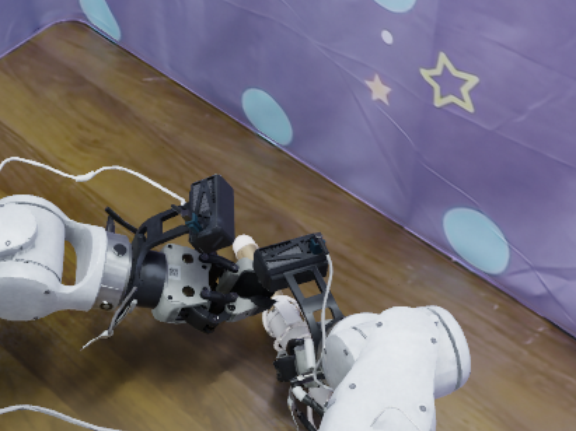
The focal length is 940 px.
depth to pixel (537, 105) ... 876 millimetres
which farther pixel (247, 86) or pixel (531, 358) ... pixel (247, 86)
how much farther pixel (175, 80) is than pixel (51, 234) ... 431 millimetres
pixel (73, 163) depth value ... 1192 millimetres
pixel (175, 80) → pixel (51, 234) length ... 481 millimetres
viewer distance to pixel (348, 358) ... 726 millimetres
